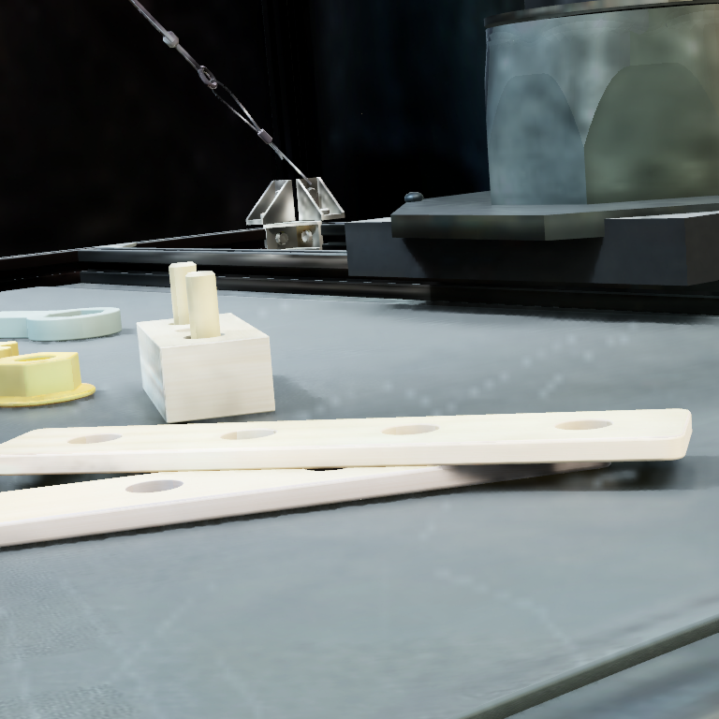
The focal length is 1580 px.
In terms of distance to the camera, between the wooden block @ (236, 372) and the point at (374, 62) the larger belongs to the point at (374, 62).
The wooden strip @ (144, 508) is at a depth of 30.1 centimetres.
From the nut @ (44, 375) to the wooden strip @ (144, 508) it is 18.0 centimetres.
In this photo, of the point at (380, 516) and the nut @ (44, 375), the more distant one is the nut @ (44, 375).
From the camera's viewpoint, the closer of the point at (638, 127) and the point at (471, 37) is the point at (638, 127).
